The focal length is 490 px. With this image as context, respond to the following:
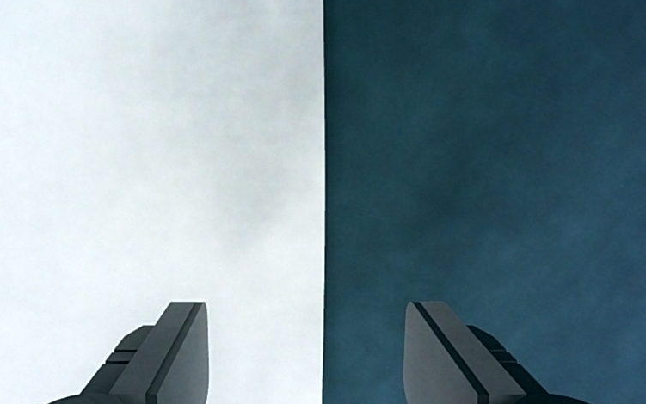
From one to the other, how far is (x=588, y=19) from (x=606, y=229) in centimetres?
5.8

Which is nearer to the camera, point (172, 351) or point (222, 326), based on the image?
point (172, 351)

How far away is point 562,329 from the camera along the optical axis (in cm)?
14.9

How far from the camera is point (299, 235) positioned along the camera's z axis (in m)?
0.137

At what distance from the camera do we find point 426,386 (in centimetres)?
9.1

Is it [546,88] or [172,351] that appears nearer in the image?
[172,351]

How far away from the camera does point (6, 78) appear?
0.125 metres

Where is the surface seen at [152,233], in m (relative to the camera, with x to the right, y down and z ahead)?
(-0.047, 0.009, 0.134)

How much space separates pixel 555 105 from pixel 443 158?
0.033m

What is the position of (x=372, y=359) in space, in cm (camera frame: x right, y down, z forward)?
(1.4, 4.6, 14.7)

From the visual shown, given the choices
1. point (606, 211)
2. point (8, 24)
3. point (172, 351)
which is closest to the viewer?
point (172, 351)

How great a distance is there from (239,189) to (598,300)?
108mm

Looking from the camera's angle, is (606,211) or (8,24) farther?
(606,211)

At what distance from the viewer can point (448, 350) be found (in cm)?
8.0

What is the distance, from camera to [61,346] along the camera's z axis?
0.448ft

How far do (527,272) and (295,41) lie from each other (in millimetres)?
92

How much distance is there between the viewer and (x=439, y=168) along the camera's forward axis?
0.139m

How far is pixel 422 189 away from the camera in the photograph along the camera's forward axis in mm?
140

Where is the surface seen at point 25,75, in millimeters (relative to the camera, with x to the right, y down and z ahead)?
(-79, -34, 125)

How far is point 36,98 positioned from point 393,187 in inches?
3.91

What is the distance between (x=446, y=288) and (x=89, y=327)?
0.338 ft

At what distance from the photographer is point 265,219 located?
0.135m

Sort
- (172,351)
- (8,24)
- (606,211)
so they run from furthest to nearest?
(606,211)
(8,24)
(172,351)
